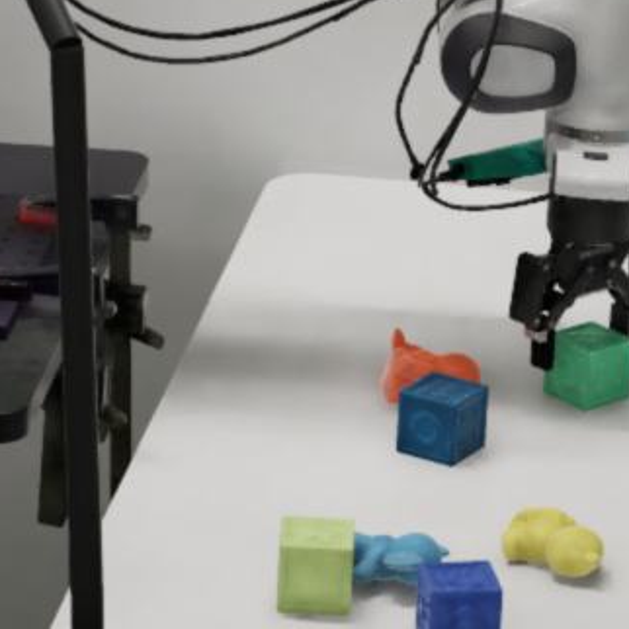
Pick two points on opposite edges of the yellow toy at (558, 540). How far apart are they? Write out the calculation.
Actual span ≈ 7.9 cm
Edge pixels: (508, 527), (603, 553)
Span in the image = √((603 - 508)² + (553 - 527)²) = 98 px
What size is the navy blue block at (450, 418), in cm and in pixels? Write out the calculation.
Actual span ≈ 7.4 cm
Edge pixels: (398, 416), (486, 421)
Span in the image = √((486 - 398)² + (421 - 416)²) = 88 px
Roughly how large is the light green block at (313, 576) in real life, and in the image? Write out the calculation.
Actual span ≈ 7.3 cm
Edge pixels: (312, 613), (317, 518)
Span in the image = √((317 - 312)² + (613 - 518)²) = 95 px
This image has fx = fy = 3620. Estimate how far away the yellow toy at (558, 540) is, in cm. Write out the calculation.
Depth = focal length · actual span / span in the image = 3620 · 7.9 / 98 = 291.8 cm
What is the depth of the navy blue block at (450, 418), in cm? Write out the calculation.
Depth = focal length · actual span / span in the image = 3620 · 7.4 / 88 = 304.4 cm
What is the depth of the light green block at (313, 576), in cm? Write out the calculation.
Depth = focal length · actual span / span in the image = 3620 · 7.3 / 95 = 278.2 cm
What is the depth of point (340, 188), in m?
3.586
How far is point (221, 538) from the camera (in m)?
2.794
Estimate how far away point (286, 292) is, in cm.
330.6
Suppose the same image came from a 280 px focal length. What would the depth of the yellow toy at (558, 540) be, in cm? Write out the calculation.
Depth = focal length · actual span / span in the image = 280 · 7.9 / 98 = 22.6 cm
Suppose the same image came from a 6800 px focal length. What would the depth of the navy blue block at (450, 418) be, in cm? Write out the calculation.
Depth = focal length · actual span / span in the image = 6800 · 7.4 / 88 = 571.8 cm
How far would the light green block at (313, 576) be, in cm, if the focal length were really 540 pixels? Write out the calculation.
Depth = focal length · actual span / span in the image = 540 · 7.3 / 95 = 41.5 cm
